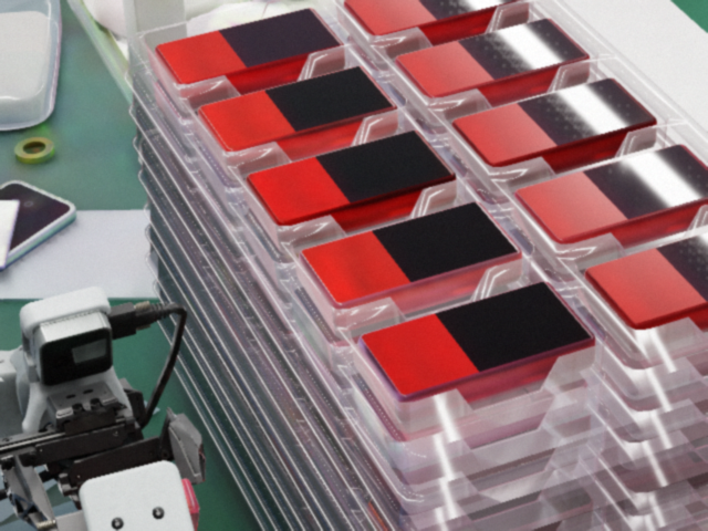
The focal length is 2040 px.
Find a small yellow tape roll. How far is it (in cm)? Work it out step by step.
Location: (34, 141)
Endpoints: (14, 151), (55, 151)
Size in pixels = 55 - 14 = 41 px
Actual size ~ 3.3 cm
Distance = focal length * actual size / size in pixels = 2040 * 3.3 / 41 = 164.2 cm
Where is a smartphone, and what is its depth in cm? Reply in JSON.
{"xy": [47, 220], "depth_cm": 158.7}
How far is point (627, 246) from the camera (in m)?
1.157
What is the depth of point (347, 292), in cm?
110.4
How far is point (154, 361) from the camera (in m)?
1.459
